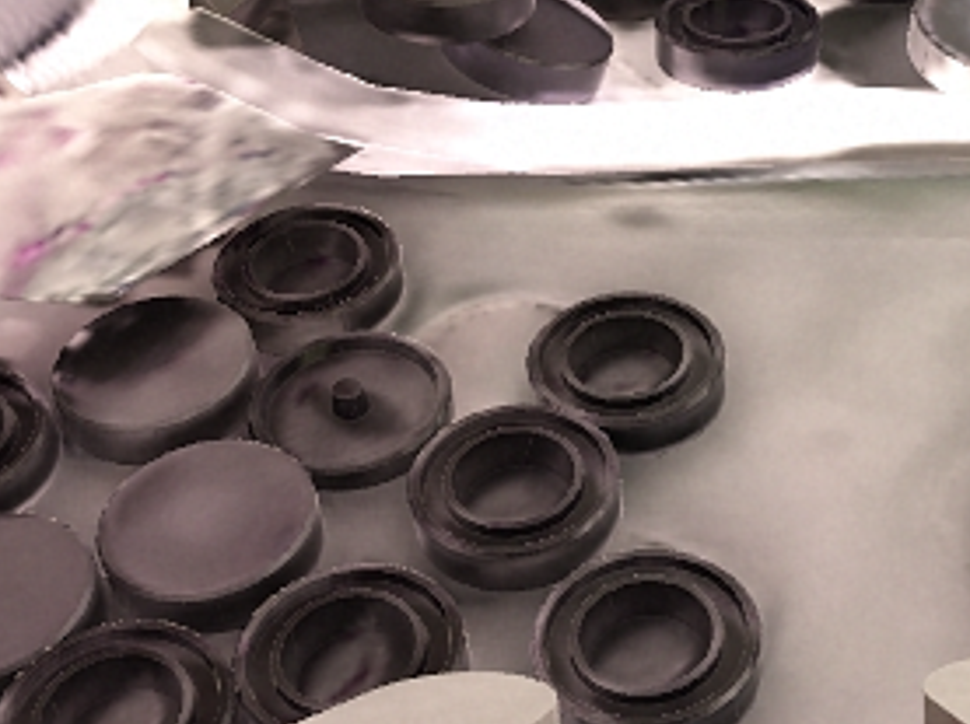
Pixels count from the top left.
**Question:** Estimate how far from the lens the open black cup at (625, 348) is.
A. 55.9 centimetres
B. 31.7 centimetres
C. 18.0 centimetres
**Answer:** B. 31.7 centimetres

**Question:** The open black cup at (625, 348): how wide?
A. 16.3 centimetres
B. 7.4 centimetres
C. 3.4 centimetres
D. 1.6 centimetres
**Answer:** C. 3.4 centimetres

